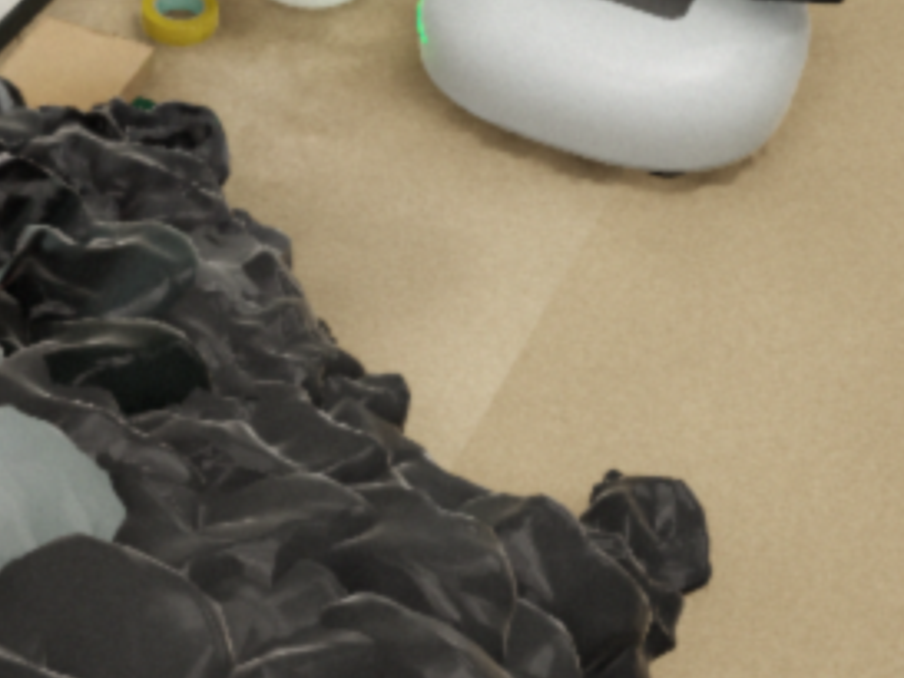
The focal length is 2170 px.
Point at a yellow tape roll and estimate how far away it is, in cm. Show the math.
Position in the image: (187, 38)
Endpoints: (139, 14), (217, 14)
Apparent size = 217 - 139 = 78 px
Actual size ~ 12.9 cm
Depth = focal length * actual size / apparent size = 2170 * 12.9 / 78 = 358.9 cm
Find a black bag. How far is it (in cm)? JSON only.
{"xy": [193, 124], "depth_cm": 328.5}
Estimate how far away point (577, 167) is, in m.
3.417
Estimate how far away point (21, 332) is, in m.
2.769
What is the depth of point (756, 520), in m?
2.897
